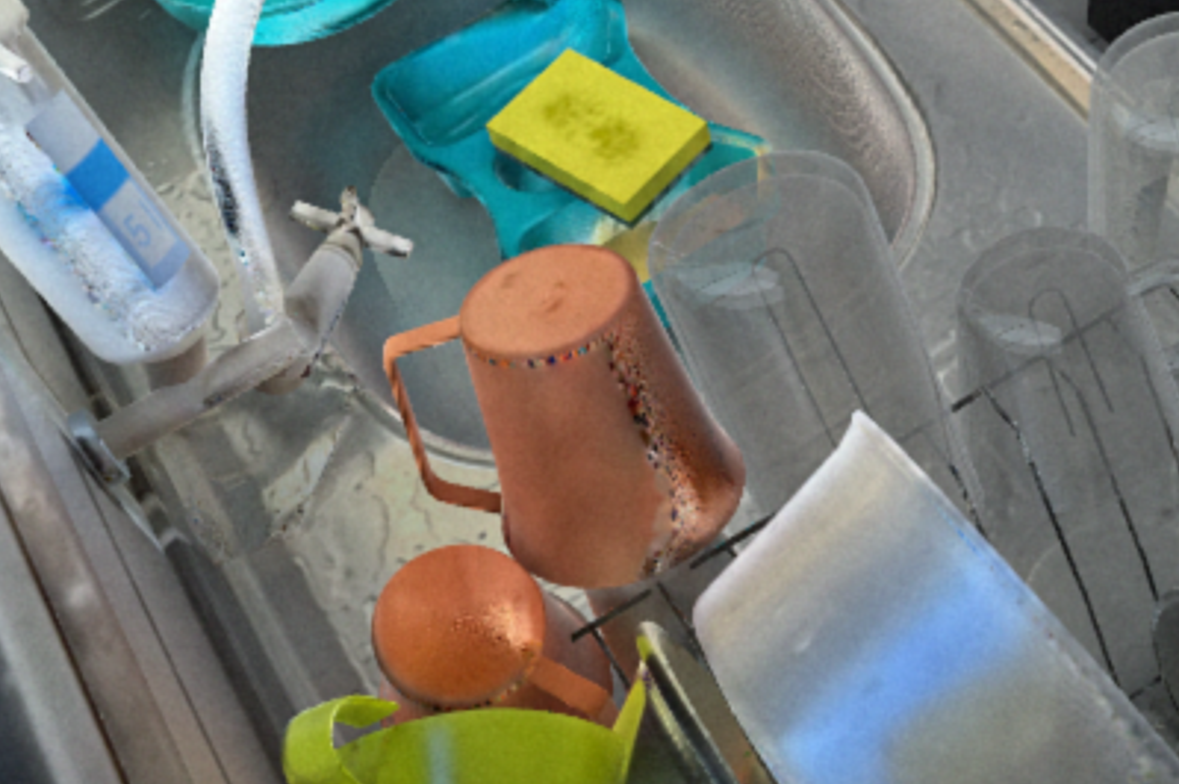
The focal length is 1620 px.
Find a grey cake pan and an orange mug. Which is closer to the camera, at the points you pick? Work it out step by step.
Grey cake pan: pixel (941, 667), depth ~ 37.7 cm
Orange mug: pixel (579, 452), depth ~ 49.8 cm
Comparison: 37.7 < 49.8
Closer to the camera: grey cake pan
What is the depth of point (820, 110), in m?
0.947
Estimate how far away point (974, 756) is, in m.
0.369
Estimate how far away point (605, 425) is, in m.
0.495
